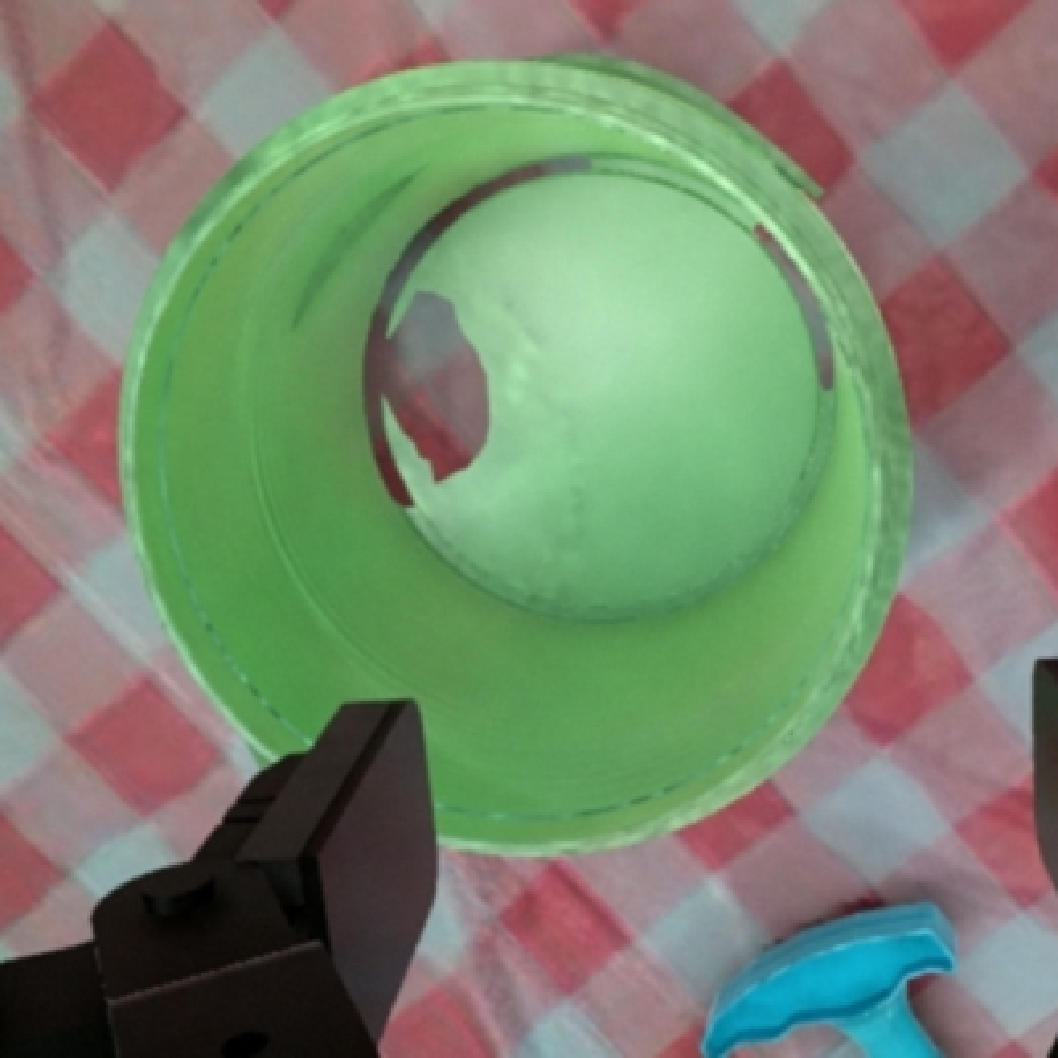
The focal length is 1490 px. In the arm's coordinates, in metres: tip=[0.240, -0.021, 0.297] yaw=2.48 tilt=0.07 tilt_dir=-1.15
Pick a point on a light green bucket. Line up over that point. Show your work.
Light green bucket: at (562, 715)
Spot straight below the gripper: (779, 420)
Offset right in the image ≈ -0.052 m
Offset up in the image ≈ -0.056 m
Image right, in the arm's axes = (cos(yaw), sin(yaw)) = (cos(2.48), sin(2.48)) = (-0.789, 0.614)
Image up, in the arm's axes = (-sin(yaw), cos(yaw)) = (-0.614, -0.789)
Move = offset right * image right + offset up * image up = -0.052 * (-0.789, 0.614) + (-0.056) * (-0.614, -0.789) = (0.075, 0.012) m
Goal = tip + move = (0.240, -0.021) + (0.075, 0.012) = (0.315, -0.009) m
Length of the move = sqrt(0.075^2 + 0.012^2) = 0.076 m
Lined up to begin with (within 0.02 m)? 0.076 >= 0.02, so no
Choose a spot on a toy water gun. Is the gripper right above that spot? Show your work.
Toy water gun: at (829, 958)
Spot straight below the gripper: (779, 420)
Offset right in the image ≈ 0.005 m
Offset up in the image ≈ -0.143 m
Image right, in the arm's axes = (cos(yaw), sin(yaw)) = (cos(2.48), sin(2.48)) = (-0.789, 0.614)
Image up, in the arm's axes = (-sin(yaw), cos(yaw)) = (-0.614, -0.789)
Move = offset right * image right + offset up * image up = 0.005 * (-0.789, 0.614) + (-0.143) * (-0.614, -0.789) = (0.084, 0.116) m
Goal = tip + move = (0.240, -0.021) + (0.084, 0.116) = (0.324, 0.095) m
Length of the move = sqrt(0.084^2 + 0.116^2) = 0.143 m
Lined up (within 0.02 m)? 0.143 >= 0.02, so no
